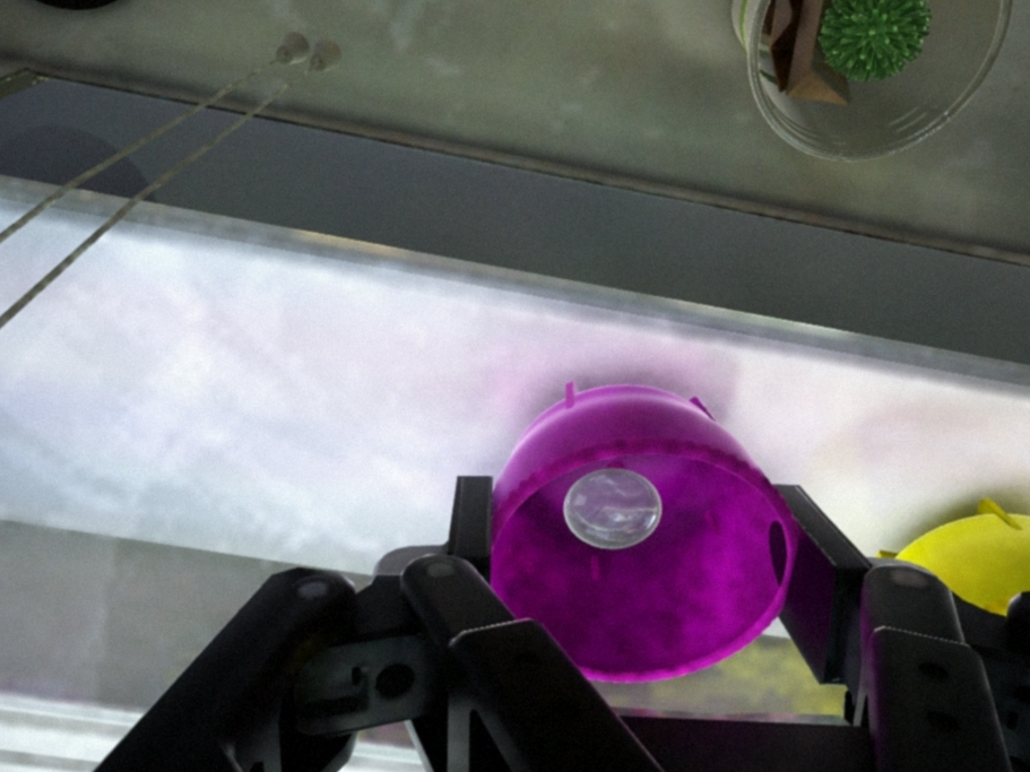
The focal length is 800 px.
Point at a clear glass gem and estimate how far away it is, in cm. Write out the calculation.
Pixel: (616, 515)
Endpoints: (564, 509), (661, 509)
Size in the image = 661 - 564 = 97 px
True size ≈ 2.1 cm
Depth = focal length × true size / size in the image = 800 × 2.1 / 97 = 17.3 cm
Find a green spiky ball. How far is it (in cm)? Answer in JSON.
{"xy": [881, 43], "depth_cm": 30.6}
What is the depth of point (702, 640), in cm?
16.3
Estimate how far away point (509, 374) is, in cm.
17.6
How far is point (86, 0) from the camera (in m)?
0.397
